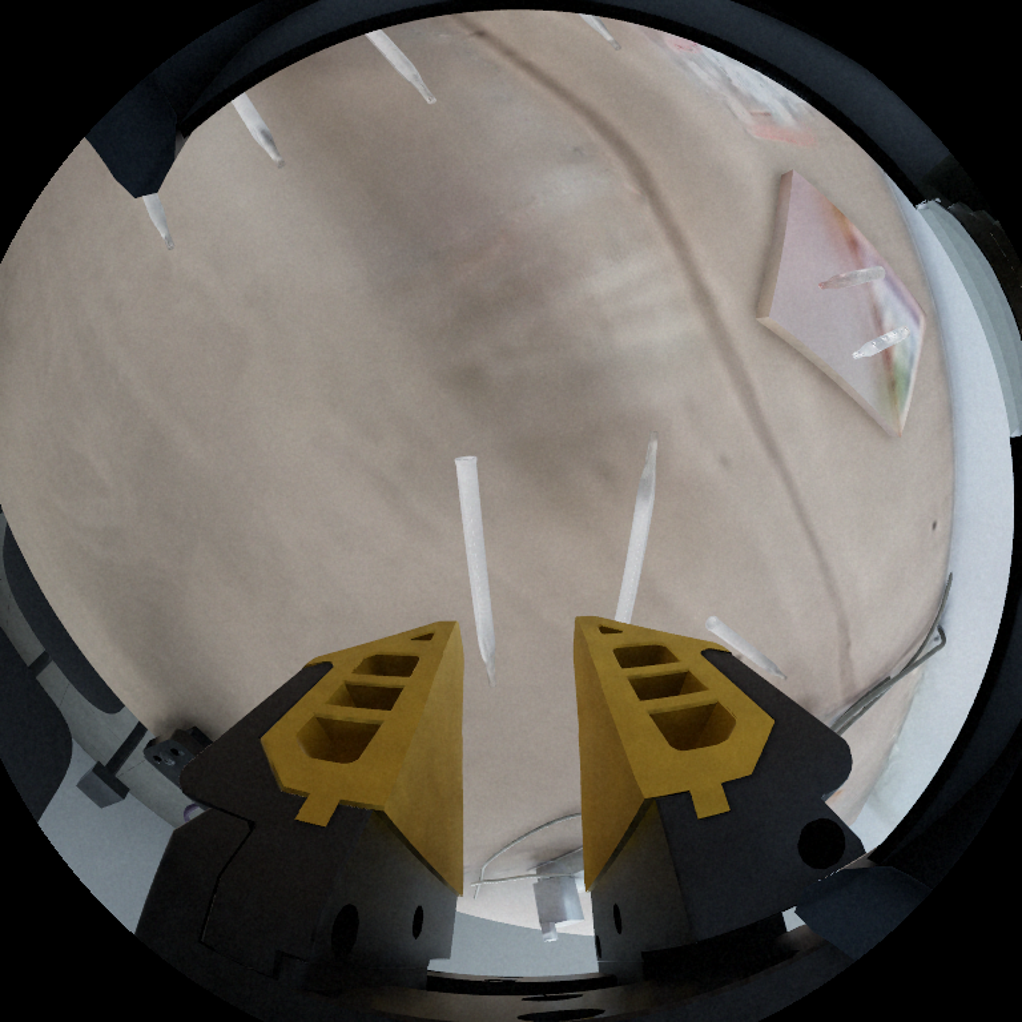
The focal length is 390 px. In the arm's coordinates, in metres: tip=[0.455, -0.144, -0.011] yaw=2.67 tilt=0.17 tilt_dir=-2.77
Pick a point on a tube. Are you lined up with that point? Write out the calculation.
Tube: at (470, 487)
Spot straight below the gripper: (499, 544)
Gap right in the picture ≈ -0.009 m
Gap up in the picture ≈ 0.025 m
Picture right, in the arm's axes = (cos(yaw), sin(yaw)) = (cos(2.67), sin(2.67)) = (-0.891, 0.454)
Picture up, in the arm's axes = (-sin(yaw), cos(yaw)) = (-0.454, -0.891)
Move = gap right · picture right + gap up · picture up = -0.009 · (-0.891, 0.454) + 0.025 · (-0.454, -0.891) = (-0.003, -0.026) m
Goal = tip + move = (0.455, -0.144) + (-0.003, -0.026) = (0.452, -0.170) m
Distance to move = √((-0.003)² + (-0.026)²) = 0.026 m
Lined up (within 0.02 m)? 0.026 ≥ 0.02, so no
